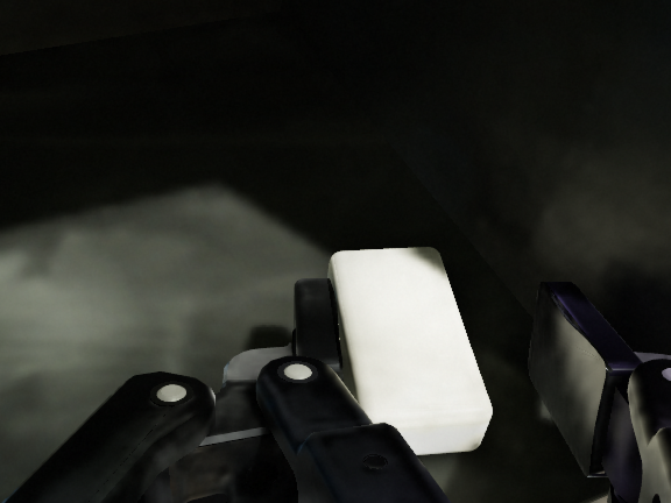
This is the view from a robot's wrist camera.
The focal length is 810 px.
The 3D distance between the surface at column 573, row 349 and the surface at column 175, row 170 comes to 12.1 centimeters.
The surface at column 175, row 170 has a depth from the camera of 22.1 centimeters.
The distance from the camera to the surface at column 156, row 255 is 19.7 centimeters.
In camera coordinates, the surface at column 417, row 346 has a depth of 16.3 centimeters.
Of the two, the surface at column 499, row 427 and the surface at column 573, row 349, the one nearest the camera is the surface at column 573, row 349.
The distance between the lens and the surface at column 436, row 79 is 20.5 centimeters.
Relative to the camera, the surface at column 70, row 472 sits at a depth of 9.5 centimeters.
